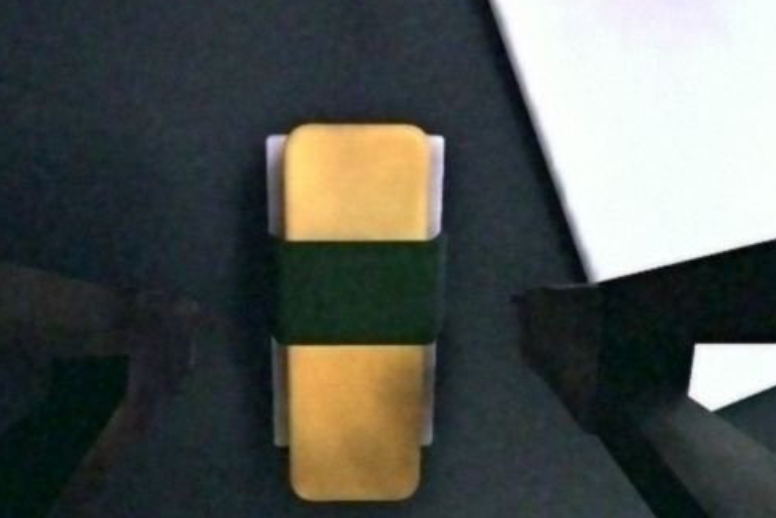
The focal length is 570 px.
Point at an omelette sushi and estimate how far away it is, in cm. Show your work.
Location: (372, 387)
Opposite edges: (354, 125), (354, 500)
Size in pixels = 500 - 125 = 375 px
Real size ≈ 7.7 cm
Depth = focal length · real size / size in pixels = 570 · 7.7 / 375 = 11.7 cm
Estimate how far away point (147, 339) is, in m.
0.09
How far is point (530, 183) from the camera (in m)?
0.14
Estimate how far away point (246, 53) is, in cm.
13.0
